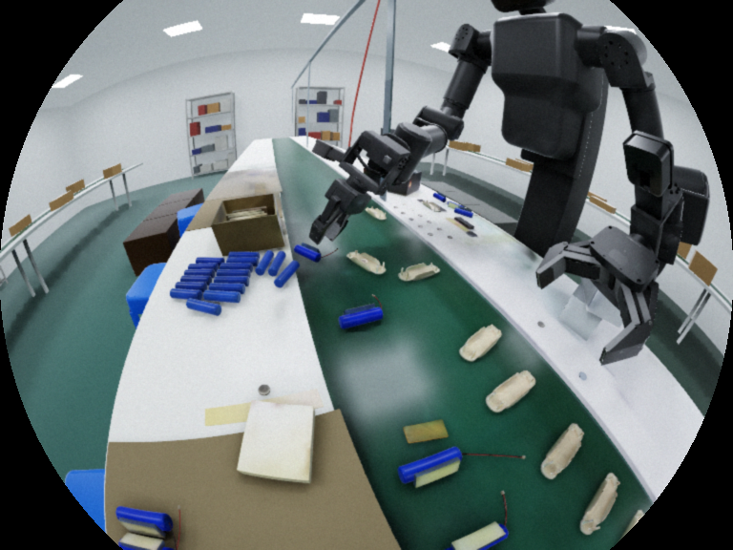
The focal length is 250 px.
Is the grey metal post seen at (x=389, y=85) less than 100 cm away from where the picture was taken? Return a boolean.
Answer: true
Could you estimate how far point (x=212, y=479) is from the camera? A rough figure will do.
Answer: 16 cm
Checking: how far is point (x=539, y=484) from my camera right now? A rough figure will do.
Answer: 17 cm
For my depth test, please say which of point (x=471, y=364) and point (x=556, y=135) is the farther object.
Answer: point (x=556, y=135)
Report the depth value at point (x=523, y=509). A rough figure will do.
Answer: 15 cm
